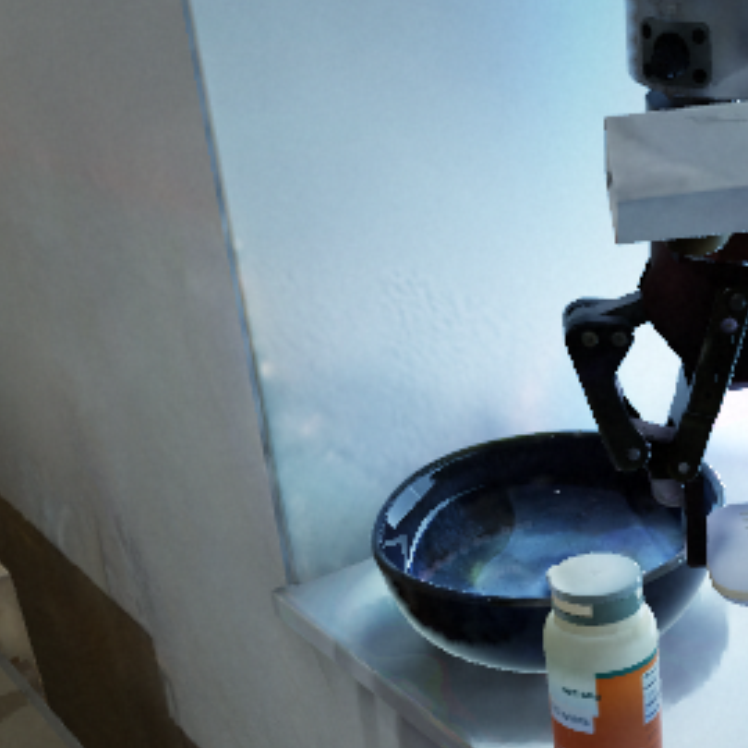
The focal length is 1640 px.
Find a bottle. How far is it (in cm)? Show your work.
Position in the image: (591, 594)
Edges: (549, 684), (659, 674)
Span in the image = √((659 − 549)² + (684 − 674)²) = 110 px
True span ≈ 4.8 cm
Depth = focal length × true span / span in the image = 1640 × 4.8 / 110 = 71.6 cm
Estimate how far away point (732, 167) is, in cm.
45.0
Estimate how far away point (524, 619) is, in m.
0.779
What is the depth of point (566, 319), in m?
0.567
